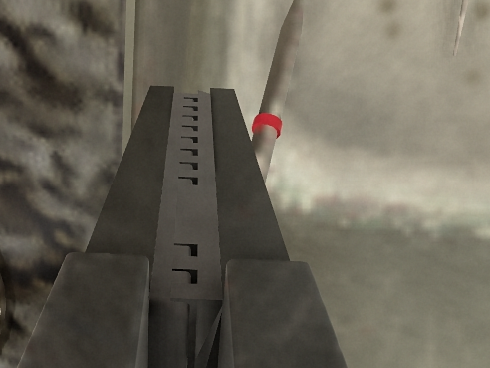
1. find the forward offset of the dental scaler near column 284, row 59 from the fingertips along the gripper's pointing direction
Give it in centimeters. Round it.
7 cm.
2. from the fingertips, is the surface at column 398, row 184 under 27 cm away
Yes.
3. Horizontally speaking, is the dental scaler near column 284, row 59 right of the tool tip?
Yes.
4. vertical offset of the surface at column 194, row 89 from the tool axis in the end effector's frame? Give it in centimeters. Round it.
Down: 3 cm.
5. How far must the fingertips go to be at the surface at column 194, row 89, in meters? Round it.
0.11 m.
